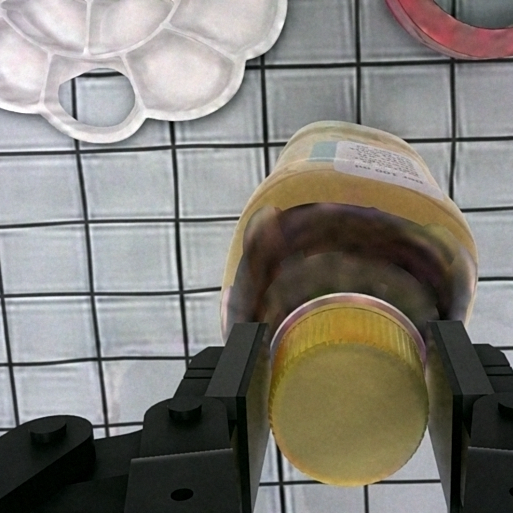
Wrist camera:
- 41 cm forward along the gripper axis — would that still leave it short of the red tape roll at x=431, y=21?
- No.
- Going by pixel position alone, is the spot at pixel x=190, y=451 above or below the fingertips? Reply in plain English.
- The spot at pixel x=190, y=451 appears below the fingertips in the picture.
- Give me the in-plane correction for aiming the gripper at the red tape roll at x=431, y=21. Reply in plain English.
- 3.9 cm to the right and 7.3 cm up in the gripper's frame.
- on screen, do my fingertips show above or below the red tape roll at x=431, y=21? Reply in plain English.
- The fingertips appear below the red tape roll at x=431, y=21 in the camera image.
